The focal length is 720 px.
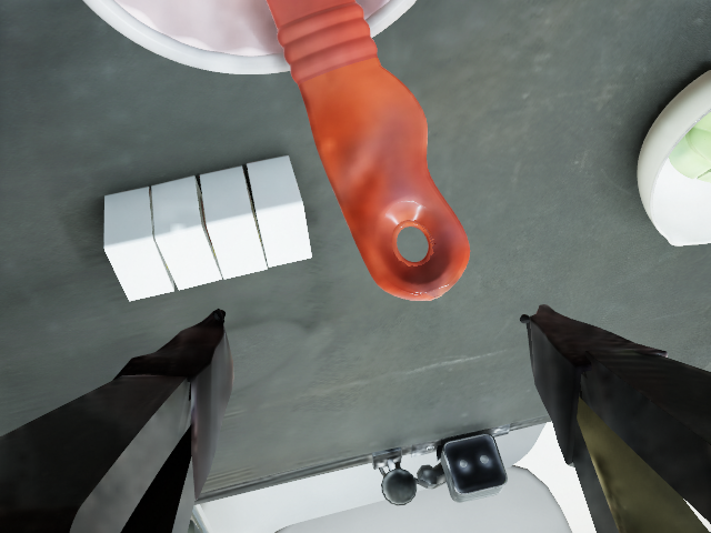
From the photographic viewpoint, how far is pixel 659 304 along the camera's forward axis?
0.53 metres

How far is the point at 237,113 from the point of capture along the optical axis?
0.33m

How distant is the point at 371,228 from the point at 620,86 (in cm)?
24.6

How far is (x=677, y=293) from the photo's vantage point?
521 millimetres

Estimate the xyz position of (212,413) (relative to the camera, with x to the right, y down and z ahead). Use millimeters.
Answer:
(-26, 27, 132)

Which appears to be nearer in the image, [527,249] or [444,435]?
[527,249]

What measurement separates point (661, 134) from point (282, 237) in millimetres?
198

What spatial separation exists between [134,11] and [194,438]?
0.11 meters

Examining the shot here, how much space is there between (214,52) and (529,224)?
282 millimetres

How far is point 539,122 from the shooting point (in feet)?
1.22

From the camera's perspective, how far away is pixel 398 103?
18.2cm

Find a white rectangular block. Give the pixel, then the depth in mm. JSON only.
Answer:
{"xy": [288, 221], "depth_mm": 330}

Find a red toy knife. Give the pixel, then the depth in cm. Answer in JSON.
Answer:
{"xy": [373, 140], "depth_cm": 18.0}

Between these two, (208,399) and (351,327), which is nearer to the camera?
(208,399)

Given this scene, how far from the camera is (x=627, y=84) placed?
369 millimetres

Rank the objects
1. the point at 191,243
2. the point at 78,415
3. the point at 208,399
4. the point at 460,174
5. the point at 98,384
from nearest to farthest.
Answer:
1. the point at 78,415
2. the point at 208,399
3. the point at 191,243
4. the point at 460,174
5. the point at 98,384

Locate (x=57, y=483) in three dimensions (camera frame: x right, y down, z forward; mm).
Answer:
(-33, 24, 81)

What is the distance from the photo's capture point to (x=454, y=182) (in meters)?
0.39

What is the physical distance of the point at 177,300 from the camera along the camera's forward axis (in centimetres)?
40.4
